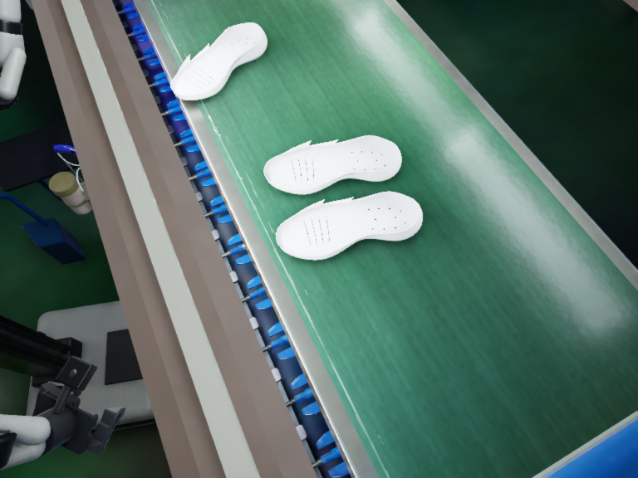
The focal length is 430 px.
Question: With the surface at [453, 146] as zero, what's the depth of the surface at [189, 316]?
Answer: -465 millimetres

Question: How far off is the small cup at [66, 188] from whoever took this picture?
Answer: 1248 millimetres

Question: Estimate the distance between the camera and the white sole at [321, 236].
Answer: 719 millimetres

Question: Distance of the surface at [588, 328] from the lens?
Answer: 660 millimetres

